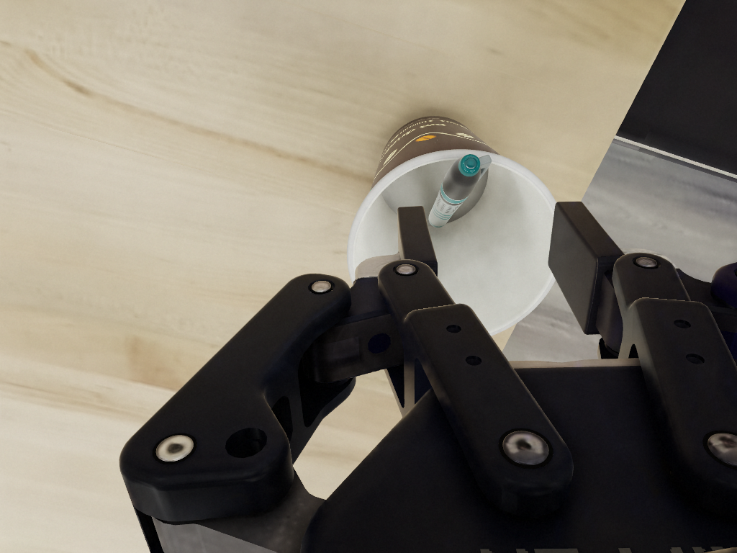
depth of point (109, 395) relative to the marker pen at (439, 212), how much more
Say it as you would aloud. one hundred thirty-nine millimetres
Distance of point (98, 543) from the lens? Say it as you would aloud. four hundred ninety-seven millimetres
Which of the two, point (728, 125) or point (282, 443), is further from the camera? point (728, 125)
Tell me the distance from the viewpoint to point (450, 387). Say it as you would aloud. eighty-three millimetres
